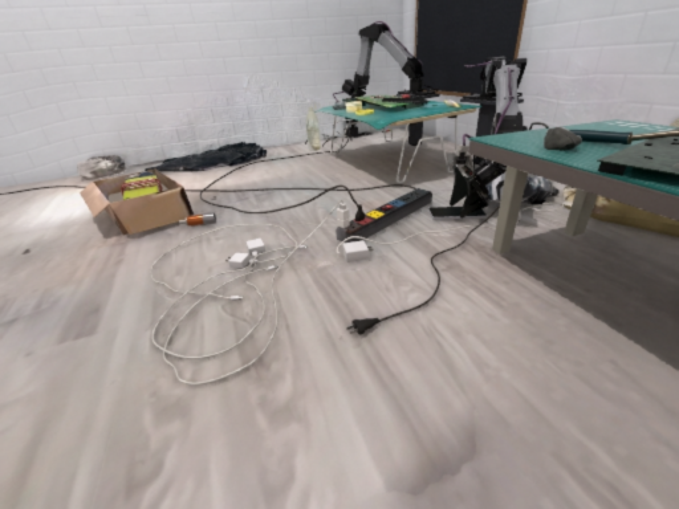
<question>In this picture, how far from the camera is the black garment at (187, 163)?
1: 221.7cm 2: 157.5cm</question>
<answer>2</answer>
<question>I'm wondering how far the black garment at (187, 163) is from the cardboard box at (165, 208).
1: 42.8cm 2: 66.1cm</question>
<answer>2</answer>
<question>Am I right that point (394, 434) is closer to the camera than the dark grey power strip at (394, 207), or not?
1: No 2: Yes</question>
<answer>2</answer>
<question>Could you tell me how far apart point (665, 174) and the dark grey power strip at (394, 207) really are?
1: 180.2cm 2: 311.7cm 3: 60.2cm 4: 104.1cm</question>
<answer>3</answer>
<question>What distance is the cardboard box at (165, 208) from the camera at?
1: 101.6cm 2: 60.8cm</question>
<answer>1</answer>
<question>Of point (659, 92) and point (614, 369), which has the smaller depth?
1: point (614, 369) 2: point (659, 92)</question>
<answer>1</answer>
